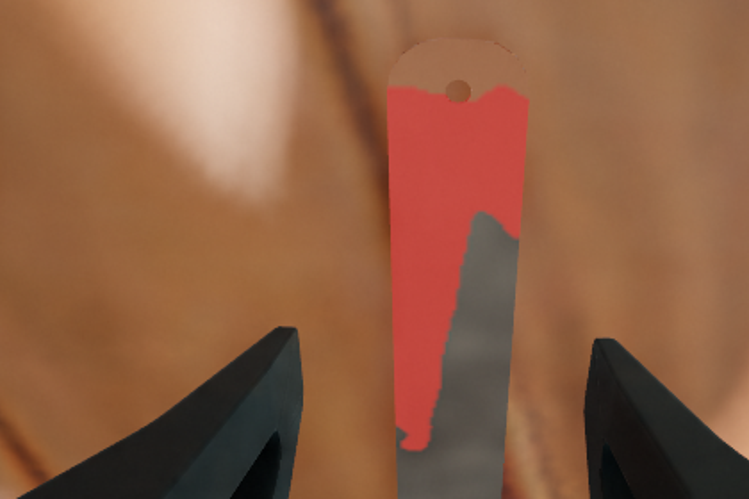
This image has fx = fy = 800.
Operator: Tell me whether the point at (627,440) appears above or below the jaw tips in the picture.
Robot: Below.
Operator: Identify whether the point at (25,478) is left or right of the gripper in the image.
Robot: Left.
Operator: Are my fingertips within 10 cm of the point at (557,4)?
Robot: Yes.
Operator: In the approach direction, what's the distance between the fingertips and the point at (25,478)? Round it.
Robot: 0.02 m.
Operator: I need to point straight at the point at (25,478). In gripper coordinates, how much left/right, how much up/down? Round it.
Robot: 0.09 m left, 0.05 m down.
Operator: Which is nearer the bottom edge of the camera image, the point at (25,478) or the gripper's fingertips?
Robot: The point at (25,478).
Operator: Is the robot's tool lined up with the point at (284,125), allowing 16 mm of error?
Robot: No.
